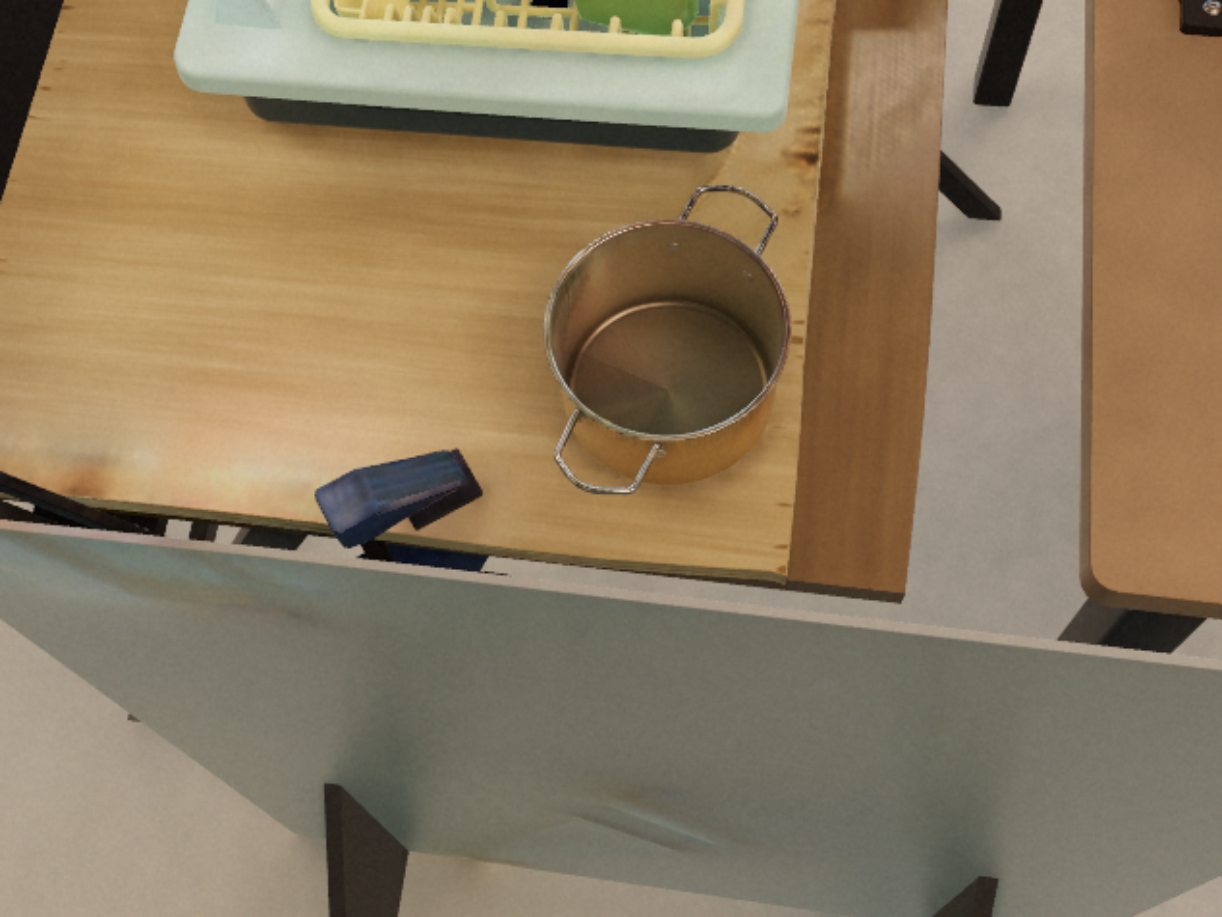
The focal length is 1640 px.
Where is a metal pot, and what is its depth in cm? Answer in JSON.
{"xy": [703, 323], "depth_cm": 72.1}
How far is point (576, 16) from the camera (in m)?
0.75
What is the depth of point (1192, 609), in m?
0.69
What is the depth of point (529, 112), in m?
0.69
